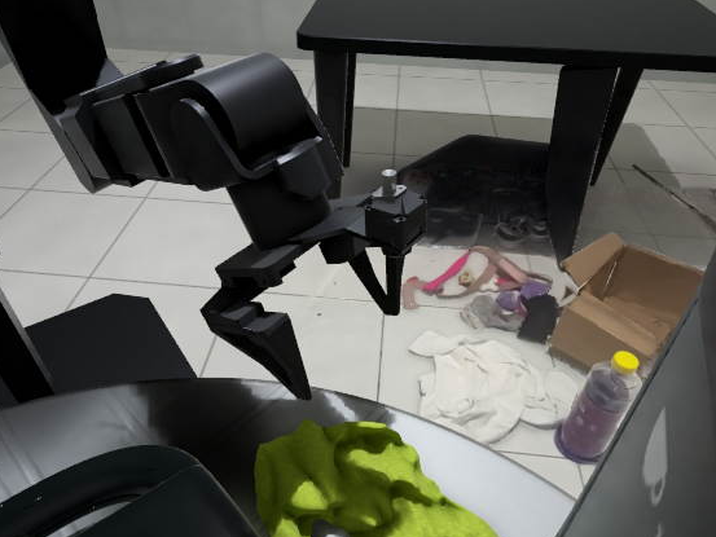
Kindly provide the distance between the black table at (527, 16) and the lime green cloth at (306, 470). Answer: 1.39 m
I'm trying to tell which is farther from the camera, the lime green cloth at (306, 470) or the grey rag at (481, 313). Answer: The grey rag
how much further back is the pink straps at (487, 251) compared to the white cloth at (481, 378) Answer: 0.42 m
Looking at this photo, is the point at (654, 307) farther from the camera than the point at (52, 372)? Answer: Yep
Find the depth of the black table at (527, 16). Answer: 1.40 m
camera to the point at (219, 497) distance pls Answer: 0.31 m
I'd like the distance from the camera to the point at (531, 423). Answer: 1.25 m
